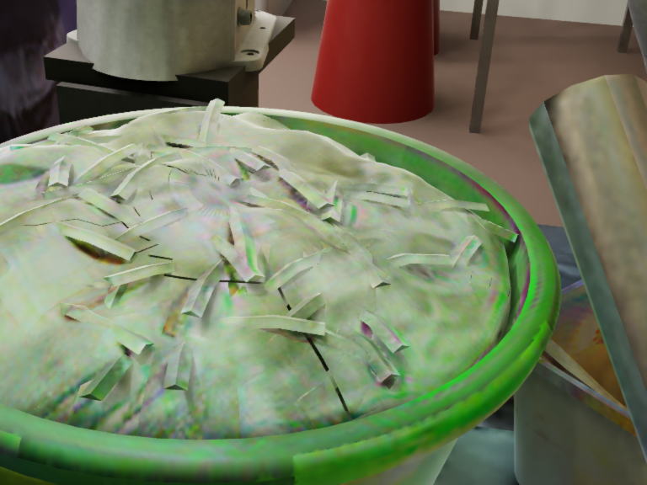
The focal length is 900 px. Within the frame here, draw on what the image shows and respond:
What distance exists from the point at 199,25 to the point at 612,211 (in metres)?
0.629

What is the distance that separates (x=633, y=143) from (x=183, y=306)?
5.55 inches

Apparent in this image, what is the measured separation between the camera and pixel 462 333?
0.923 feet

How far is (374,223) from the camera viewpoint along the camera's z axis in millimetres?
309

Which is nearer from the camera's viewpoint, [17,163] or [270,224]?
[270,224]

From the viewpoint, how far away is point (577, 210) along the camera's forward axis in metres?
0.181

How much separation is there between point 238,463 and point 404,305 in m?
0.081

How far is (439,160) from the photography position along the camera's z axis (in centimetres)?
38.2

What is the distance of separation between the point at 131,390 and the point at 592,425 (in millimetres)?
174

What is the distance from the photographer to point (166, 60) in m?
0.755

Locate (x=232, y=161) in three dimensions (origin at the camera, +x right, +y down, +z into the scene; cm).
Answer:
(-3.4, -3.0, 33.7)

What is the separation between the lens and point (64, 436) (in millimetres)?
226

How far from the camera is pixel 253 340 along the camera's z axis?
0.257m

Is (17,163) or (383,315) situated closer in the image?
(383,315)

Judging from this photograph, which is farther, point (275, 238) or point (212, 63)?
point (212, 63)

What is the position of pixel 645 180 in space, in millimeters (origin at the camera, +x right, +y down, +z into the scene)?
(63, -12, 175)

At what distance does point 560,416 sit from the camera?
342mm

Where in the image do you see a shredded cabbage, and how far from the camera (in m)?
[275,229], 0.292 m
